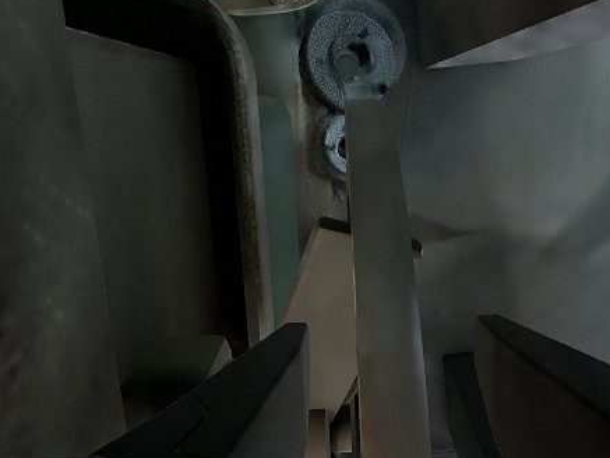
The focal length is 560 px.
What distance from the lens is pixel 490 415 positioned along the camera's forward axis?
0.093 metres

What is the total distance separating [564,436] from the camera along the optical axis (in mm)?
67

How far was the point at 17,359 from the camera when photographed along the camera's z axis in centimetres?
13.5

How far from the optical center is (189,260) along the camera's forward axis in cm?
31.2

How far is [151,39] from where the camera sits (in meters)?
0.343

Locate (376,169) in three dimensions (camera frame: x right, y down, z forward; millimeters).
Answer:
(19, -16, 146)

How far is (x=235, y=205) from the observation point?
0.362 m

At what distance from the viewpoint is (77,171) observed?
0.168 m

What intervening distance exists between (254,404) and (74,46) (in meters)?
0.162

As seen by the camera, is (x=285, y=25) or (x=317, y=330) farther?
(x=285, y=25)

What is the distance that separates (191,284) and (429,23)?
1.744ft

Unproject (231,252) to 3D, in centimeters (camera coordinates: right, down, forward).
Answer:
(-4.6, 1.5, 36.9)

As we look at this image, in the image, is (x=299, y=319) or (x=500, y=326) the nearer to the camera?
(x=500, y=326)

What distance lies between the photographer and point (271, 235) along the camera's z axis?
0.648 meters

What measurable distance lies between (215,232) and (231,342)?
76mm

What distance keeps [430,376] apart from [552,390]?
0.899 m

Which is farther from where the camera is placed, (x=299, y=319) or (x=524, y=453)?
(x=299, y=319)
